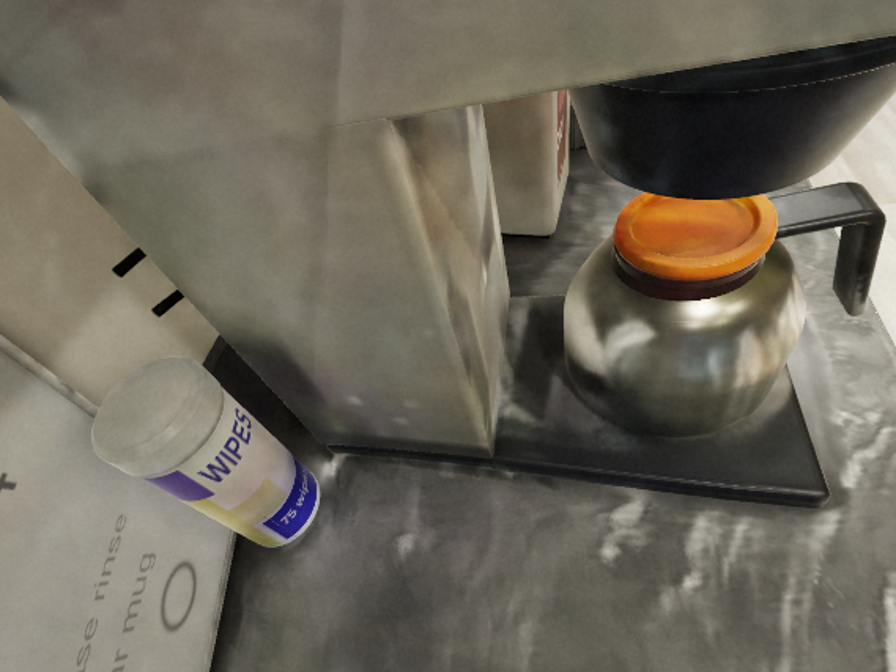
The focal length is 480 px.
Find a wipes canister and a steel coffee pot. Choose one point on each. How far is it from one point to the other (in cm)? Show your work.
Wipes canister: pixel (230, 482), depth ≈ 35.1 cm
Steel coffee pot: pixel (679, 331), depth ≈ 32.2 cm
Difference in the image plane ≈ 33.0 cm
Depth difference = 35.1 - 32.2 = 2.9 cm
Straight-line distance = √(difference in the image plane² + depth difference²) = √(33.0² + 2.9²) = 33.1 cm
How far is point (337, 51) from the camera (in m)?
0.17
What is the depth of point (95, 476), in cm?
33.5
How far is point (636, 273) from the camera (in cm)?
32.8
